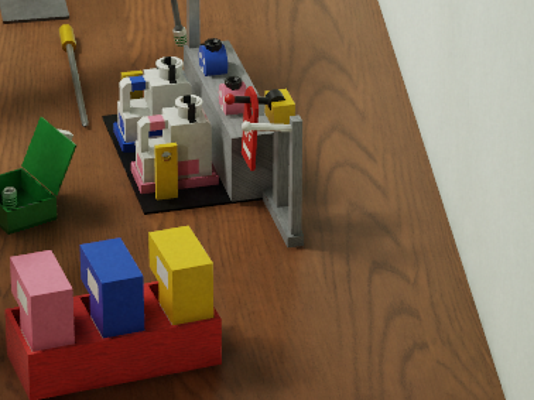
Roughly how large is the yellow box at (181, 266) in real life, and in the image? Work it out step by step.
Actual size ≈ 10.8 cm
Opposite edges: (174, 227), (191, 322)
Apparent size = √((191 − 174)² + (322 − 227)²) = 97 px
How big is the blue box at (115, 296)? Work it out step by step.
Actual size ≈ 10.7 cm
Opposite edges: (105, 240), (122, 334)
Apparent size = √((122 − 105)² + (334 − 240)²) = 96 px
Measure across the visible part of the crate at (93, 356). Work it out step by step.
Actual size ≈ 23.3 cm
Opposite edges: (8, 356), (220, 317)
Apparent size = √((220 − 8)² + (356 − 317)²) = 216 px
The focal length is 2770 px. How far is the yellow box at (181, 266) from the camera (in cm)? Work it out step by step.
Distance = focal length × actual size ÷ apparent size = 2770 × 10.8 ÷ 97 = 308.4 cm
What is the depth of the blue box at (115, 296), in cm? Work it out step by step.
Distance = focal length × actual size ÷ apparent size = 2770 × 10.7 ÷ 96 = 308.7 cm
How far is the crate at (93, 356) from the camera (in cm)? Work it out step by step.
Distance = focal length × actual size ÷ apparent size = 2770 × 23.3 ÷ 216 = 298.8 cm
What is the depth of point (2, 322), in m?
3.094
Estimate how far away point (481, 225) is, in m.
3.082
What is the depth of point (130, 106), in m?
3.438
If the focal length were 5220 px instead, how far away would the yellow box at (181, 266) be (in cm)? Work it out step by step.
Distance = focal length × actual size ÷ apparent size = 5220 × 10.8 ÷ 97 = 581.2 cm
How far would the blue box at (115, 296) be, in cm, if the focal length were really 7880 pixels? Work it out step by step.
Distance = focal length × actual size ÷ apparent size = 7880 × 10.7 ÷ 96 = 878.3 cm
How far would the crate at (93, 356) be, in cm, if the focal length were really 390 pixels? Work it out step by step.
Distance = focal length × actual size ÷ apparent size = 390 × 23.3 ÷ 216 = 42.1 cm
